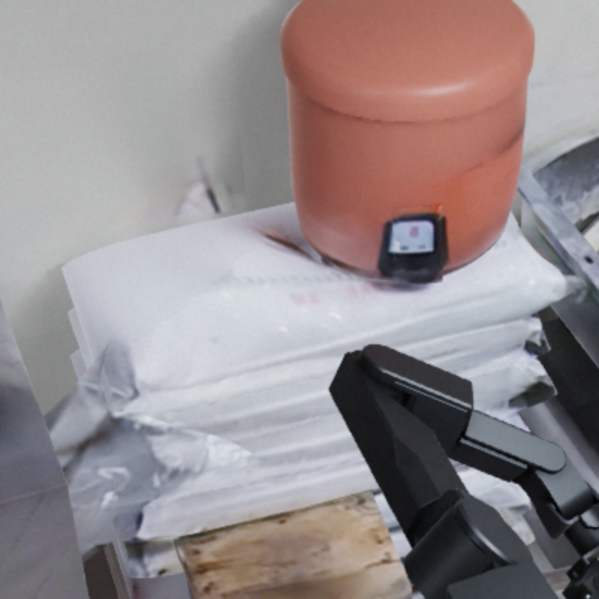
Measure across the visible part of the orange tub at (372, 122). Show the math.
Real span ≈ 39.2 cm
Edge pixels: (289, 142), (523, 142)
Span in the image = 523 - 289 = 234 px
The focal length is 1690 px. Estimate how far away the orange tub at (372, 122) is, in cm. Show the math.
Depth = focal length * real span / span in the image = 1690 * 39.2 / 234 = 283.1 cm
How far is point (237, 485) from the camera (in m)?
2.94
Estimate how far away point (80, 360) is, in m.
3.12
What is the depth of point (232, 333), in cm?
282.5
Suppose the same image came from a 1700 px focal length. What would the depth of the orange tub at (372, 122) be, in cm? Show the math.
Depth = focal length * real span / span in the image = 1700 * 39.2 / 234 = 284.8 cm
